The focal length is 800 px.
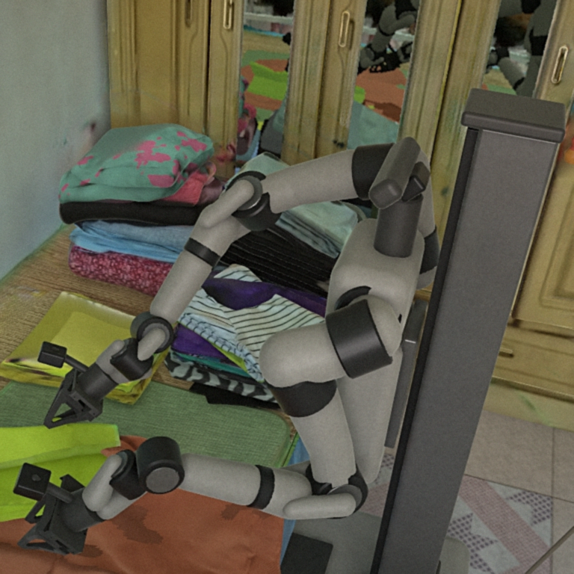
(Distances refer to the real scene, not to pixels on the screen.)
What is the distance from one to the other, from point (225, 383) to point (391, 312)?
69.4cm

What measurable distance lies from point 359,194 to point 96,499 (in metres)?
0.612

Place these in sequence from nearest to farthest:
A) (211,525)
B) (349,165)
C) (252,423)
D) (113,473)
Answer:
(113,473) < (349,165) < (211,525) < (252,423)

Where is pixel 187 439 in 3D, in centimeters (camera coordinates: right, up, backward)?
(-19.6, -30.1, -157.8)

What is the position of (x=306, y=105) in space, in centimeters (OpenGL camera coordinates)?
(5.1, 47.2, -208.0)

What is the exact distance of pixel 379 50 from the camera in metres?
1.953

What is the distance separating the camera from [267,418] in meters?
1.645

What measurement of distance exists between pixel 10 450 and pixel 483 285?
33.39 inches

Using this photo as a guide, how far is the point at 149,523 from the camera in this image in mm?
1390

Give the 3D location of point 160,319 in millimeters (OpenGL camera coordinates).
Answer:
(-212, -54, -1344)

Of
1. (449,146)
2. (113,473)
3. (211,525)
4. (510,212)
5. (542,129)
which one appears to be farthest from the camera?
(449,146)

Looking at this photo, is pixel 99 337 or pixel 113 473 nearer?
pixel 113 473

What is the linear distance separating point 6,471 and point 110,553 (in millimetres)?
255

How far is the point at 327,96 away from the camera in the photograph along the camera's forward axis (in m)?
2.053

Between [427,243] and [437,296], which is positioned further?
[427,243]

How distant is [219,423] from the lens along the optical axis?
1624 mm

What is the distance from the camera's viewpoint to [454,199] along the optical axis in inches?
42.56

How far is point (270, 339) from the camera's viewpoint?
109.3 centimetres

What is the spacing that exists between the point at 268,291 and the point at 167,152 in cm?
41.2

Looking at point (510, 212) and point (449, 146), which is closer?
point (510, 212)

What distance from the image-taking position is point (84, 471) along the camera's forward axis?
56.83 inches

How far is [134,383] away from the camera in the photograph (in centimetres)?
166.8

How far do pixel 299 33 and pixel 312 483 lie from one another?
1.196 m
